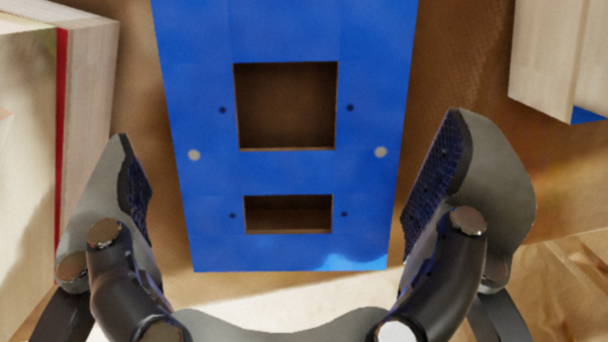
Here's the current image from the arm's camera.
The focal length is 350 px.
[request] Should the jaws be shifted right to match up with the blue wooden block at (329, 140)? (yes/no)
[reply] Yes
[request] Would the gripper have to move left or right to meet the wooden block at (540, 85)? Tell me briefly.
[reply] Right, that's it.
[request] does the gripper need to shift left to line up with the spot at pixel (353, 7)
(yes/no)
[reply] No
